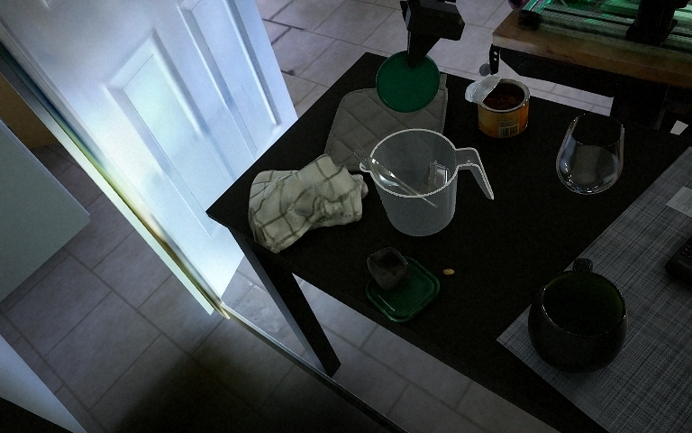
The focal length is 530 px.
Query: How far away does the green lid near x=392, y=86 sit from the point where this was shot? Round it.
Result: About 72 cm
Query: Pixel x=659, y=244 and the clear glass near x=582, y=145: distance? Round it.
Result: About 17 cm
Query: Estimate the camera's range to pixel x=509, y=82. Round it.
Result: About 90 cm
